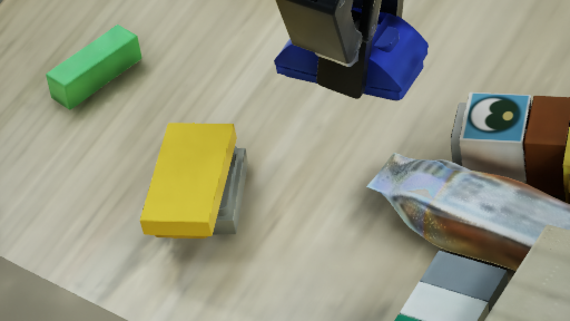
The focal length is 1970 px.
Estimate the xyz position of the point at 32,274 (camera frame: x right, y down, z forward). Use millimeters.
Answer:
(-87, 39, 676)

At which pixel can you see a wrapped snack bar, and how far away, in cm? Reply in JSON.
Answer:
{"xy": [448, 197], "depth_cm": 87.0}

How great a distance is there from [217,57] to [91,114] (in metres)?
0.07

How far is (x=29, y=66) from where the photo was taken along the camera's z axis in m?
1.01

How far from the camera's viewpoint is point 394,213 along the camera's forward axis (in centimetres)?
89.8

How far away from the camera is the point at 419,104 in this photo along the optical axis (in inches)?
37.35

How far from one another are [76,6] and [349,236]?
234 mm

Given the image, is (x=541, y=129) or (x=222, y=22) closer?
(x=541, y=129)

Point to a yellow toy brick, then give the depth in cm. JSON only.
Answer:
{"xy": [183, 207], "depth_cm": 87.8}

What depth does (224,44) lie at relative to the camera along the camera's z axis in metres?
1.00

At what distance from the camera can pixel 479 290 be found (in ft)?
2.67

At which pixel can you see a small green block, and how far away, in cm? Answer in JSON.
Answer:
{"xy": [92, 75], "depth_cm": 97.9}

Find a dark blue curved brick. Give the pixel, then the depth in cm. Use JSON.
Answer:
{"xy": [390, 78], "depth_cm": 85.9}

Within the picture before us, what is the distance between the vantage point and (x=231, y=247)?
2.943ft

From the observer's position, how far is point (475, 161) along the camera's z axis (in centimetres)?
88.8

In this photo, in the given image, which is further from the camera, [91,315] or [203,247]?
[203,247]

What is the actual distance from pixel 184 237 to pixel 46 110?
0.14 meters

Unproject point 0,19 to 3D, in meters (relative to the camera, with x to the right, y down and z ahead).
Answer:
(-0.150, -0.074, 1.041)

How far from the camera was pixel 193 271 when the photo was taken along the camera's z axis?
2.919ft

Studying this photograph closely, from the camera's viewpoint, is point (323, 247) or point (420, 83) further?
point (420, 83)

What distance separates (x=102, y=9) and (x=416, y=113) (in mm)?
191
